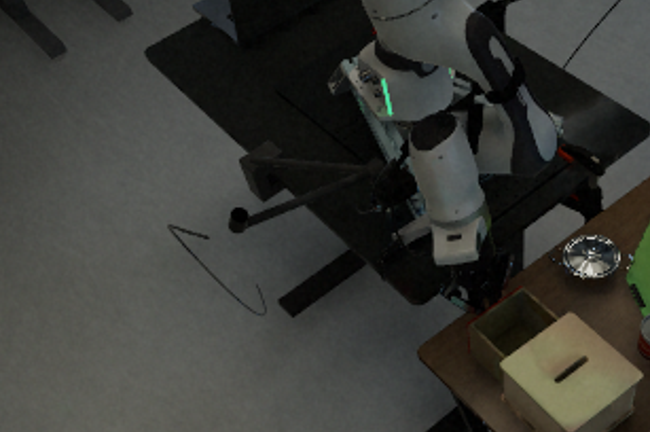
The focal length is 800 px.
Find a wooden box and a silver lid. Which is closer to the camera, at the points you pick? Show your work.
Wooden box: at (587, 394), depth ≈ 115.3 cm
Silver lid: at (596, 253), depth ≈ 137.3 cm
Depths: 115.3 < 137.3
Closer: wooden box
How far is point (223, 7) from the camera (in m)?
1.874
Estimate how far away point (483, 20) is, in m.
1.003
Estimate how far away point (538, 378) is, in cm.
117.6
